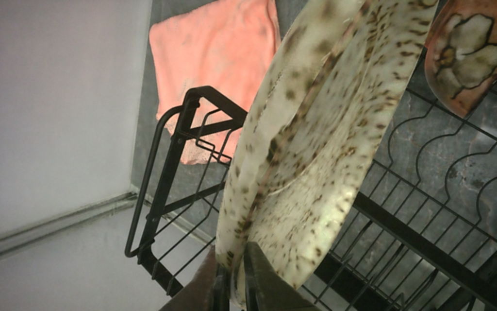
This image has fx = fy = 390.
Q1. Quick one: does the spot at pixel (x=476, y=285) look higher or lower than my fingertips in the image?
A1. lower

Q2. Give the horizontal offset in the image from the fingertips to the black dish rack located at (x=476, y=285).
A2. 13.3 centimeters right

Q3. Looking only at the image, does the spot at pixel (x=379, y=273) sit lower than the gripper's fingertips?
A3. yes

